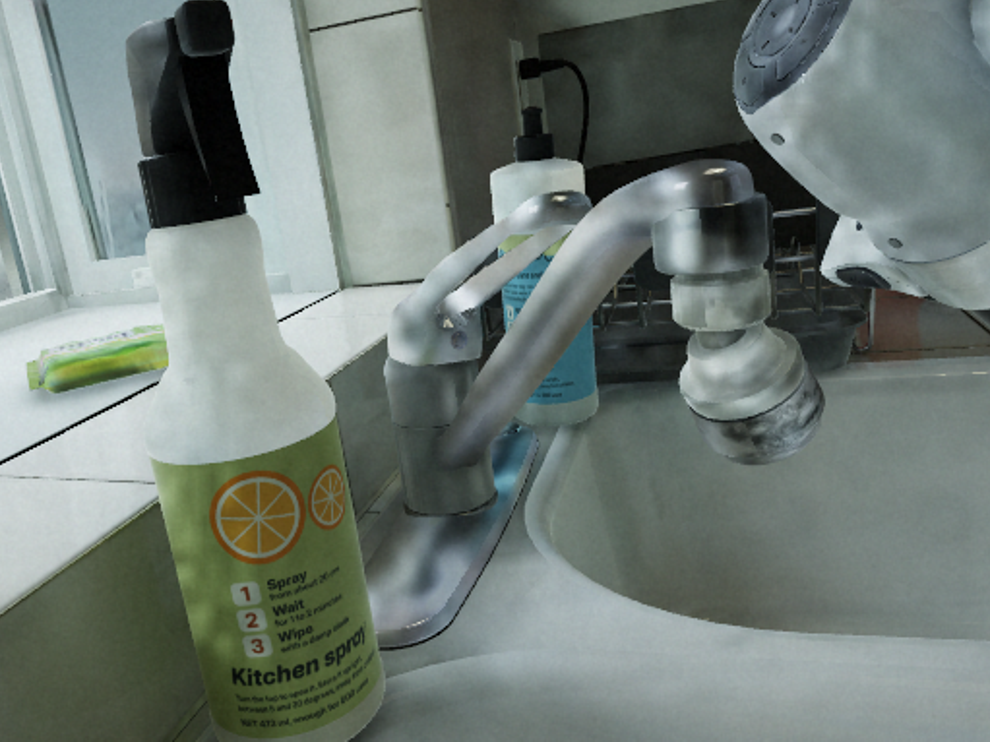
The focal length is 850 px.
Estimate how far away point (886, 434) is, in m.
0.613
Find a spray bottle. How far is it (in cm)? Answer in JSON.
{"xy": [291, 636], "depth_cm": 28.4}
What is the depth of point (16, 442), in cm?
42.3
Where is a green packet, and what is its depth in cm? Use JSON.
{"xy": [113, 365], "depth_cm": 52.0}
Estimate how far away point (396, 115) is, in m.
0.713
